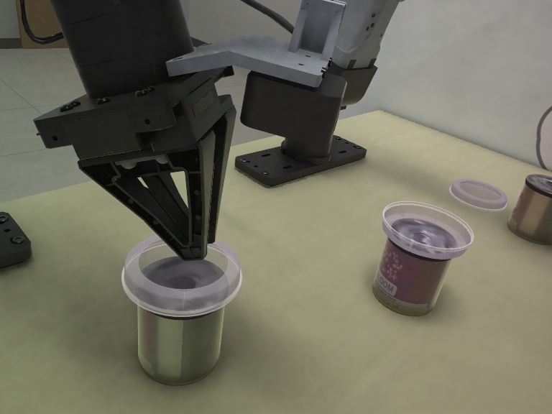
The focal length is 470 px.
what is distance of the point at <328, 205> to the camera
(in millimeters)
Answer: around 542 mm
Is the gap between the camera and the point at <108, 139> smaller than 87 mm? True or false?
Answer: false
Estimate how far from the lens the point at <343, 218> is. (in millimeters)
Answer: around 521 mm
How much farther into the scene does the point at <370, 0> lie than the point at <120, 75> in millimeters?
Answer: around 275 mm
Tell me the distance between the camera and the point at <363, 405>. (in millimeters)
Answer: around 306 mm
